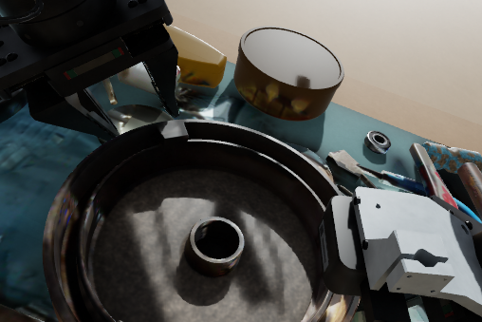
Measured across, the brown round tub at (277, 82) comes to 0.105 m.
The depth of the paintbrush at (417, 149) is 0.398 m.
